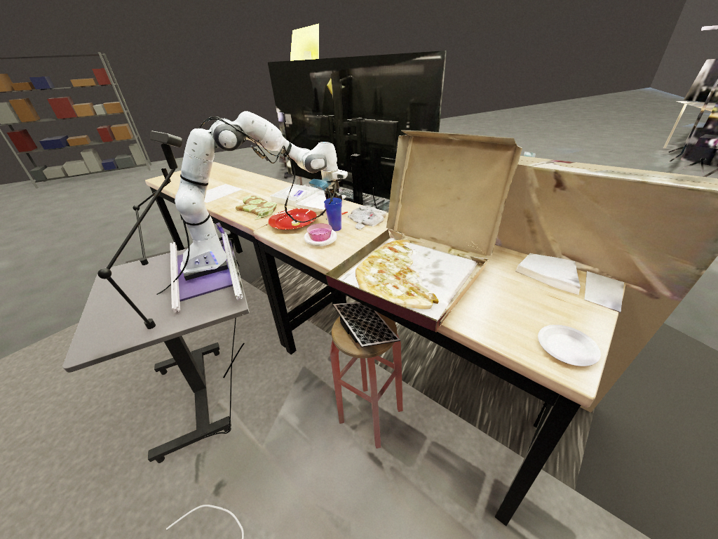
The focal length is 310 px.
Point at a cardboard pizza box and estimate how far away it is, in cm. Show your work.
Location: (459, 199)
Edges: (390, 195), (493, 250)
Apparent size = √((493 − 390)² + (250 − 195)²) = 117 px
Actual size ≈ 50.9 cm
Depth = focal length × actual size / apparent size = 310 × 50.9 / 117 = 134.9 cm
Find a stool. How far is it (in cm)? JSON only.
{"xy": [341, 344], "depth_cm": 135.3}
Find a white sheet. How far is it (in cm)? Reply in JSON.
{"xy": [609, 289], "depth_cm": 108.9}
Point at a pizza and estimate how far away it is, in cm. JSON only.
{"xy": [382, 271], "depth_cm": 122.6}
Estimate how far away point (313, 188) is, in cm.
200.4
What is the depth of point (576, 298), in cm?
106.4
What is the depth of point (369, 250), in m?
1.372
